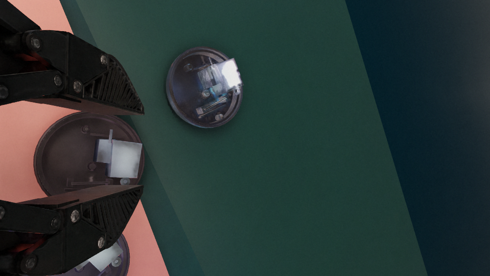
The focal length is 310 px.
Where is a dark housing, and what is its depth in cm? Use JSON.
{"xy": [206, 88], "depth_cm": 25.3}
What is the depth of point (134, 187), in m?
0.175
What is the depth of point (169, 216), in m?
0.246
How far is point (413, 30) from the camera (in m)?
0.440
